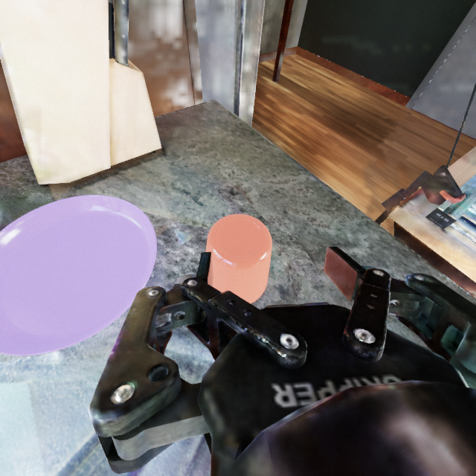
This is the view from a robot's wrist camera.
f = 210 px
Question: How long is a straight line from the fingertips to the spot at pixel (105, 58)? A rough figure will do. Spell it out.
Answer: twenty-nine centimetres

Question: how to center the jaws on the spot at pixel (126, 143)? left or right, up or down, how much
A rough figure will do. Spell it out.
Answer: left eighteen centimetres / up nine centimetres

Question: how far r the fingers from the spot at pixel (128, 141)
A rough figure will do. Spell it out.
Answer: twenty-nine centimetres

